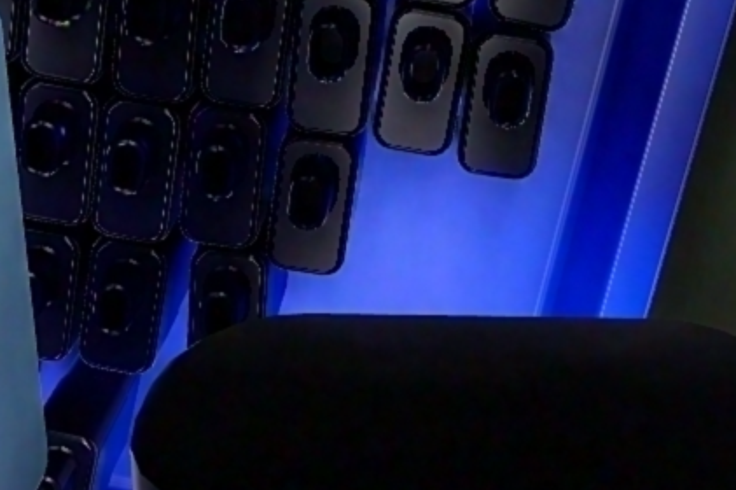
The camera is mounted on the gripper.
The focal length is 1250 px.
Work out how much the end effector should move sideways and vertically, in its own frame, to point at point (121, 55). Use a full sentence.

To line the gripper up with point (121, 55) in its own frame, it should move 9.8 cm left and 8.3 cm down.

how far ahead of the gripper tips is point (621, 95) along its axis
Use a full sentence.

In the gripper's forward direction, the gap from the tips to point (621, 95) measures 31.1 cm.

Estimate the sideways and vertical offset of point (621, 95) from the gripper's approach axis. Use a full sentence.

To line the gripper up with point (621, 95) in its own frame, it should move 4.8 cm right and 11.2 cm down.

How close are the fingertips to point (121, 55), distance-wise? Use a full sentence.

The distance from the fingertips to point (121, 55) is 29.8 cm.

